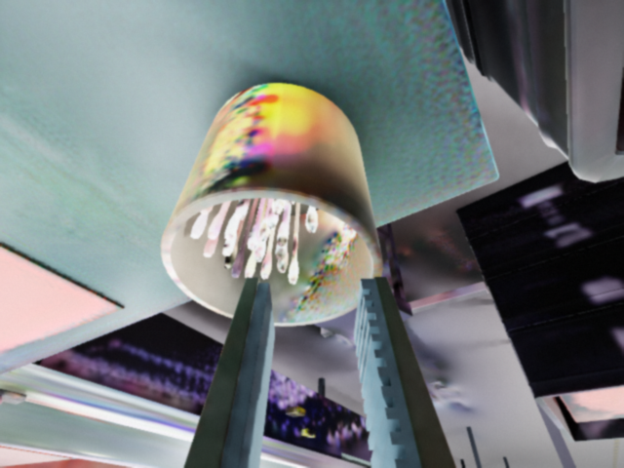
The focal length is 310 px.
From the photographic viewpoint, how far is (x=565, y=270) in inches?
31.38

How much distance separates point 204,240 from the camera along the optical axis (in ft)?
0.47

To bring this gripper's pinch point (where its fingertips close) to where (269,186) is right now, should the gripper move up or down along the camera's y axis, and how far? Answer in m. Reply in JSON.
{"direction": "up", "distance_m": 0.036}

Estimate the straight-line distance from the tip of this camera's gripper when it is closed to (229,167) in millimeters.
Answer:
52

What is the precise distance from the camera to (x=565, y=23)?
0.331 ft

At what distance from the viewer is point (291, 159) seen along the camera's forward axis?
0.10m

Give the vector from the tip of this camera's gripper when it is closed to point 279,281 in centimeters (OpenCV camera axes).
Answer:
(-1.8, 0.3, 7.1)

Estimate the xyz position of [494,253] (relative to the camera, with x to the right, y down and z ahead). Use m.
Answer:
(0.561, 0.061, 0.941)

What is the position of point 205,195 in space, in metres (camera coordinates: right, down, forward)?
(-0.032, -0.011, 0.091)

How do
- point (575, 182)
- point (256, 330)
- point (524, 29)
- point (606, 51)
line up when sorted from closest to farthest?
point (256, 330), point (606, 51), point (524, 29), point (575, 182)

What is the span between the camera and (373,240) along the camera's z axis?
0.334 ft

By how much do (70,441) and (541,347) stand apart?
1.25 metres

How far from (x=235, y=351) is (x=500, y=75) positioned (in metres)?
0.22

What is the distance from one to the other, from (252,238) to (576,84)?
131 millimetres

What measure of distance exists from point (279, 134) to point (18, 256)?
0.26 meters

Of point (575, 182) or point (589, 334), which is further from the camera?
point (575, 182)

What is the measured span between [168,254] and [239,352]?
0.06 metres

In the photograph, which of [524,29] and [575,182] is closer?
[524,29]

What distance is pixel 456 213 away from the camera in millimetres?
1127

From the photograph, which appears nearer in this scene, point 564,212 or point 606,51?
point 606,51

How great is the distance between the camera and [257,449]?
6.6cm

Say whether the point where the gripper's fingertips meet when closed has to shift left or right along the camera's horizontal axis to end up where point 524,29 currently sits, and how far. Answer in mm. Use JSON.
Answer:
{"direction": "right", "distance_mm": 93}

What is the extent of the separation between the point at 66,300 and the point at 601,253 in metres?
1.07

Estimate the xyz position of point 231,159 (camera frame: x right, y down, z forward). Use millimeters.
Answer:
(-26, -24, 101)

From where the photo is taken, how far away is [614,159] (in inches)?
5.14

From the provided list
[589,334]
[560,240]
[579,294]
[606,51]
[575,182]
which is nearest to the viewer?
[606,51]

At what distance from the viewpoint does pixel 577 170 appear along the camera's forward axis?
13.5 centimetres
